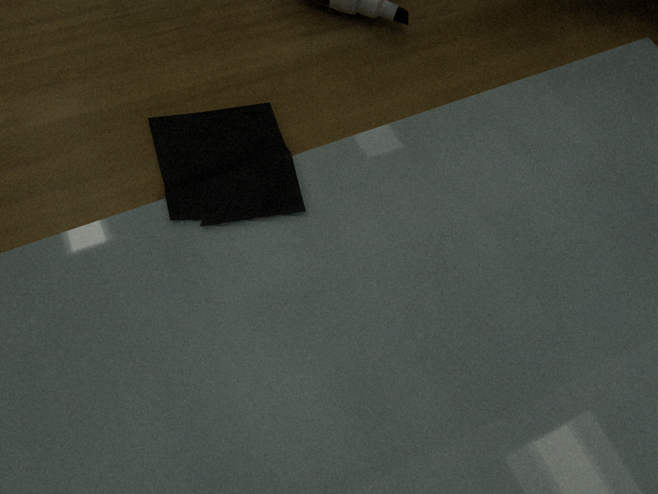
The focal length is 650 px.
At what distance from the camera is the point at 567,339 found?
0.232m

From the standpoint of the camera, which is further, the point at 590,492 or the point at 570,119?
the point at 570,119

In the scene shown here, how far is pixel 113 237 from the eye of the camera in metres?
0.223

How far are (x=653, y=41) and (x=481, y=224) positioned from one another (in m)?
0.151

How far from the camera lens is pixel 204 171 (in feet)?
0.795

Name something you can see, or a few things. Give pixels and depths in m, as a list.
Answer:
- black tape [218,150]: 0.248 m

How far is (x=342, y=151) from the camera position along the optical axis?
0.254 m

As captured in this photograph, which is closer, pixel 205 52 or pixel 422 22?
pixel 205 52

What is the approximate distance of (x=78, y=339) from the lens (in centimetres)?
20.6

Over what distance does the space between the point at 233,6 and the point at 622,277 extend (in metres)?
0.197

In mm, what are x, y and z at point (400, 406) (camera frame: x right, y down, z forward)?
(23, 52, 211)

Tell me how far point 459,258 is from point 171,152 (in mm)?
115

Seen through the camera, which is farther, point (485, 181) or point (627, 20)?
point (627, 20)

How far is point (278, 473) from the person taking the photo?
0.196 m

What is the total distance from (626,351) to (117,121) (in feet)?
0.680

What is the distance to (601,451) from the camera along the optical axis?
8.46 inches

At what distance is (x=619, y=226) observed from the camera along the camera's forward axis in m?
0.258

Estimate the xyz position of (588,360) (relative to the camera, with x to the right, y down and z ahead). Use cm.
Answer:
(9.2, 4.0, 22.9)
